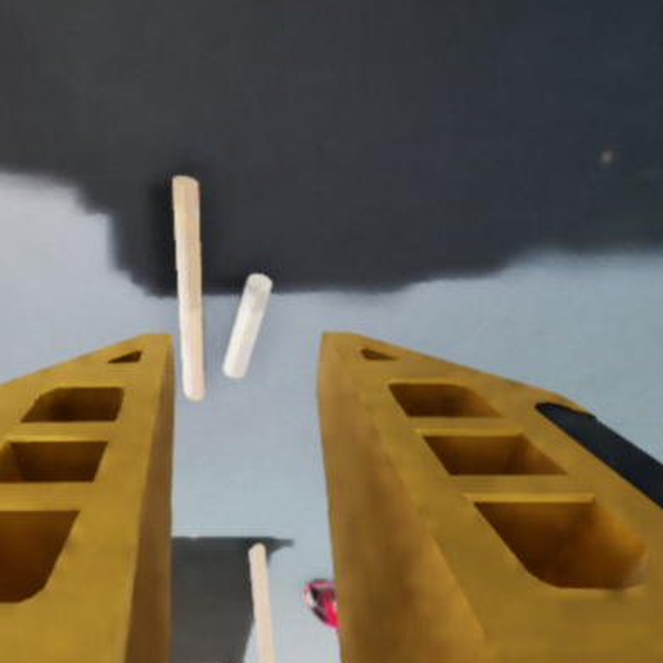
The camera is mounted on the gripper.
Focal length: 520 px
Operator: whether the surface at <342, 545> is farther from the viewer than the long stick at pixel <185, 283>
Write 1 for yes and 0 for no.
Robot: 0
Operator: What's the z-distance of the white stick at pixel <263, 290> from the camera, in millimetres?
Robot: Approximately 136 millimetres.
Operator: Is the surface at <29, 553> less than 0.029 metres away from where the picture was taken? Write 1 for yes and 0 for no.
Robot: 0
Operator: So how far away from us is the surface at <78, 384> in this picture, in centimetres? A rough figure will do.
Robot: Maybe 6 centimetres.
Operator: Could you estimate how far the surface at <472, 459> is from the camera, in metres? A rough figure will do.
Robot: Depth: 0.07 metres.
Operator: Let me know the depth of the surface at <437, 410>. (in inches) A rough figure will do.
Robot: Its depth is about 3 inches.
